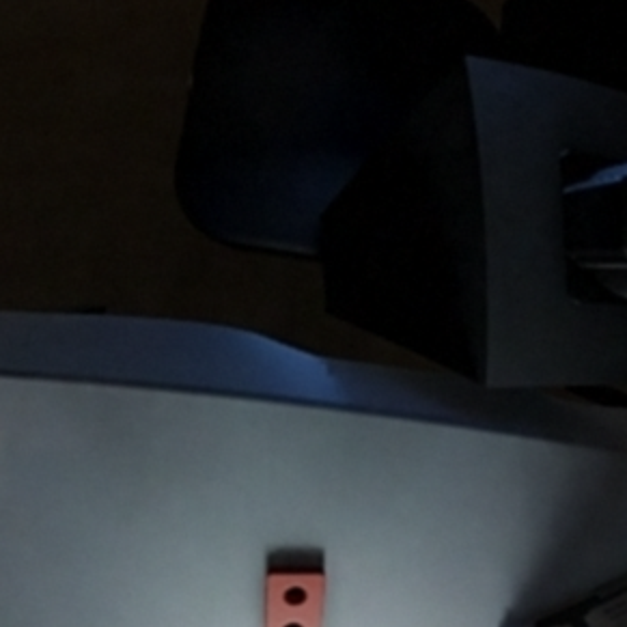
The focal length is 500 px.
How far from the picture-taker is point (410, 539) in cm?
19.6

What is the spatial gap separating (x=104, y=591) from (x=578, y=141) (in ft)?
0.962

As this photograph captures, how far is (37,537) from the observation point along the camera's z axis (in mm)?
179

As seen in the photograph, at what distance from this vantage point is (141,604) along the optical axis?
0.608 feet

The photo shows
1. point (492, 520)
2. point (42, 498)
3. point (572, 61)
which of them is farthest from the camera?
point (572, 61)

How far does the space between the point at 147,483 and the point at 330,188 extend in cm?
58.3

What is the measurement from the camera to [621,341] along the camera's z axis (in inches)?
8.03

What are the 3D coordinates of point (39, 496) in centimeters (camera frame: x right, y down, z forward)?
(-11.6, 7.2, 17.8)

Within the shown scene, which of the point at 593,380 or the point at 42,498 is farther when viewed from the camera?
the point at 593,380

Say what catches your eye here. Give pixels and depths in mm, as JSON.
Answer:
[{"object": "red block", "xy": [283, 606], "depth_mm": 185}]

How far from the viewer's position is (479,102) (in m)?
0.191

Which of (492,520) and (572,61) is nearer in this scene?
(492,520)

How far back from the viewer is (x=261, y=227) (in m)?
0.698

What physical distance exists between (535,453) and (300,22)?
0.703 meters

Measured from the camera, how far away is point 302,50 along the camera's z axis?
26.96 inches

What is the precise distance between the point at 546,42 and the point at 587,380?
801mm

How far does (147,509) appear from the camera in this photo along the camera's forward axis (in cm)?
18.4

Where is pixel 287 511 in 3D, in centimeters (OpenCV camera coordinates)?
(-1.0, 8.0, 19.0)
